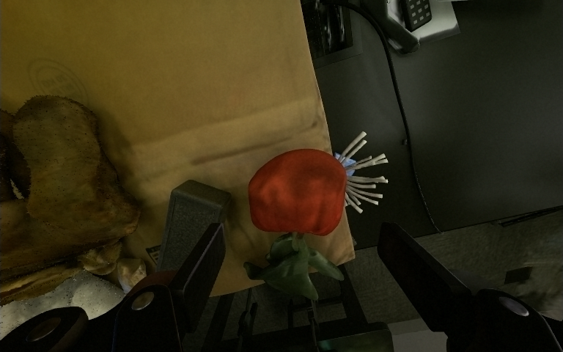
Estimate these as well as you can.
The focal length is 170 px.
**Question:** Is the brown plush animal at (34, 229) nearer to the point the photo was taken from than the red turnip plushie at (306, 191)? (Y/N)
**Answer:** N.

**Question:** Along the viewing direction, how far away is point (470, 125)? Roughly is fine.
**Answer:** Approx. 41 cm.

**Question:** Check if point (514, 39) is closer to camera than point (98, 83). (Y/N)
**Answer:** N.

**Question:** Guess how far point (59, 147) is from the lens. Roughly is fine.
**Answer:** Approx. 12 cm.

**Question:** Which is the closer of the two, point (490, 116) or point (128, 119)?
**Answer:** Point (128, 119).

**Question:** how far away is the red turnip plushie at (306, 191) from the brown plush animal at (34, 229)
Roughly is fine.
**Answer:** Approx. 21 cm.

**Question:** Taking depth into account, what's the distance between point (59, 147) and point (514, 39)? Roughly is fine.
**Answer:** Approx. 74 cm.

